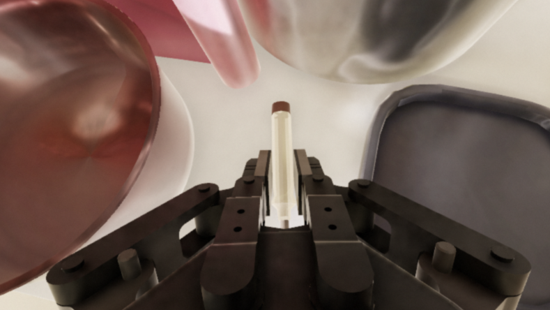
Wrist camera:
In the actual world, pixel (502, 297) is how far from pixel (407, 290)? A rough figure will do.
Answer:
About 1 in.
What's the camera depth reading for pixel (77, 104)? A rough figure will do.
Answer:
8 in.
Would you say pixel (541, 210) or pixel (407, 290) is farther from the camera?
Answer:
Pixel (541, 210) is more distant.
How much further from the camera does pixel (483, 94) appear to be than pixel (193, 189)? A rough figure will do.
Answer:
2 in, approximately.
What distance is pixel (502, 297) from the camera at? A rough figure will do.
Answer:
Close to 3 in.
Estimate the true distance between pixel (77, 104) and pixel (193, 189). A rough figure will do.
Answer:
Roughly 6 in.
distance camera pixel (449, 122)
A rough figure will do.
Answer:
The camera is 7 in from pixel (449, 122).
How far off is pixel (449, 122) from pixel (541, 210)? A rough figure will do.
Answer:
I'd say 3 in.
